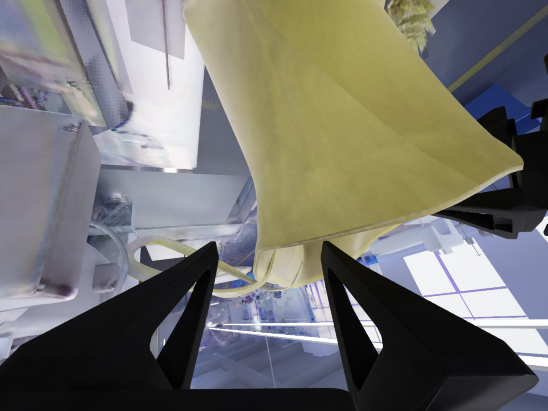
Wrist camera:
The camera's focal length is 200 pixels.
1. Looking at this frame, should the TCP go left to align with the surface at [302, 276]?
No.
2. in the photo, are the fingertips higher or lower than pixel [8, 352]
In the photo, the fingertips appear higher than pixel [8, 352].
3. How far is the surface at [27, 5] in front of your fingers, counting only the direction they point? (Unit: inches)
Measured along the approach axis, the fingertips are short of the surface at [27, 5] by 6.1 inches.
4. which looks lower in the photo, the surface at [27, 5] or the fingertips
In the photo, the fingertips appear lower than the surface at [27, 5].
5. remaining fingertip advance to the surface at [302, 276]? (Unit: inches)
The remaining forward travel before the fingers are even with the surface at [302, 276] is 6.2 inches.
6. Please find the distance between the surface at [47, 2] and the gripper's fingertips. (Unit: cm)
The distance separating the surface at [47, 2] from the fingertips is 30.1 centimeters.
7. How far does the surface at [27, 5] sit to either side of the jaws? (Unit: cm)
The side offset from the fingertips to the surface at [27, 5] works out to 22.0 centimeters left.
